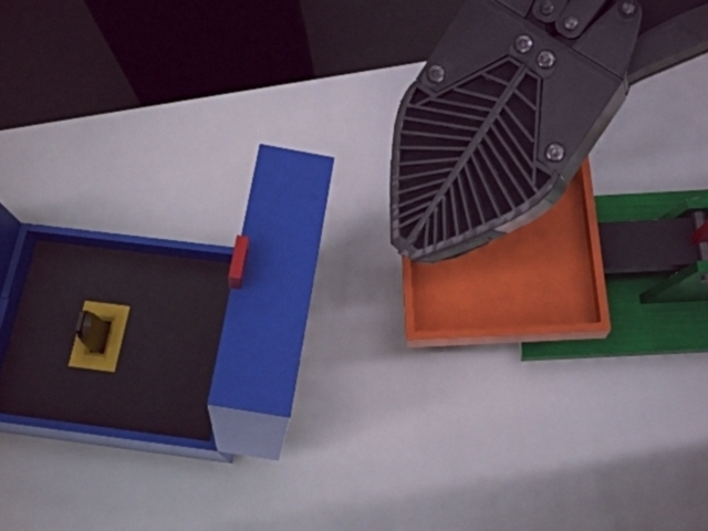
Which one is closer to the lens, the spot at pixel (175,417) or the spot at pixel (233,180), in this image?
the spot at pixel (175,417)
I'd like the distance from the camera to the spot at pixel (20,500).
36.2 cm
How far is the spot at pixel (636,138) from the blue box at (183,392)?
21.2 cm
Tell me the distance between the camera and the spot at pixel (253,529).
35.2 cm
